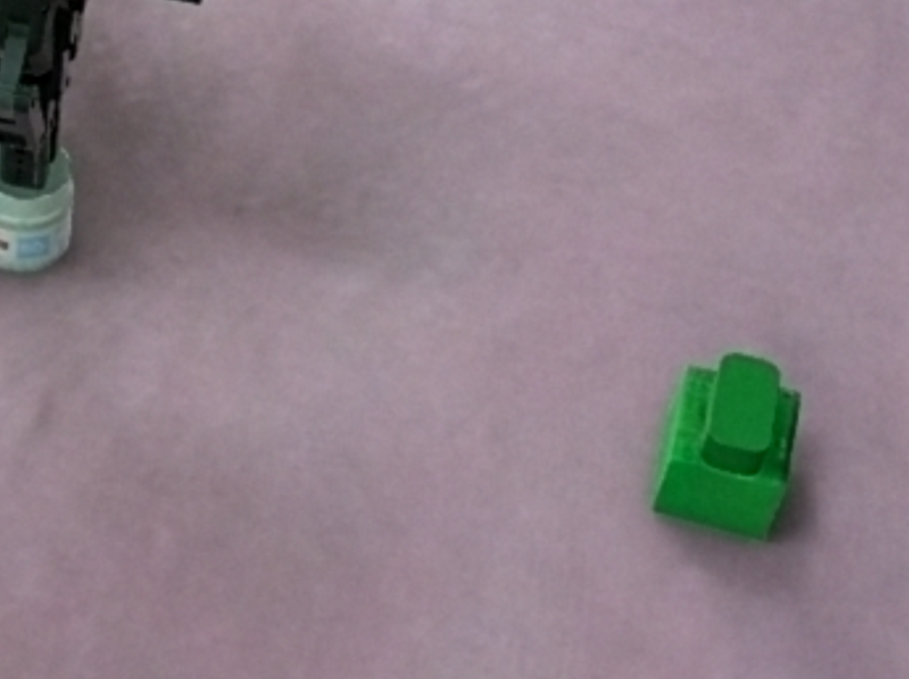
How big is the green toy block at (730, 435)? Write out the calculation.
Actual span ≈ 8.0 cm
Opposite edges: (708, 525), (750, 355)
Apparent span = √((750 − 708)² + (525 − 355)²) = 175 px
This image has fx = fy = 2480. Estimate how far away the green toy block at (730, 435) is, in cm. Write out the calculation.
Distance from the camera = focal length × actual span / apparent span = 2480 × 8.0 / 175 = 113.4 cm
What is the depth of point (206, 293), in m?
1.189
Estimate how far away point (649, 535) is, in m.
1.113
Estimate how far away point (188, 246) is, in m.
1.210
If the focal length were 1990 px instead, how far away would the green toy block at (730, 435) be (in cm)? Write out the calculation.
Distance from the camera = focal length × actual span / apparent span = 1990 × 8.0 / 175 = 91.0 cm
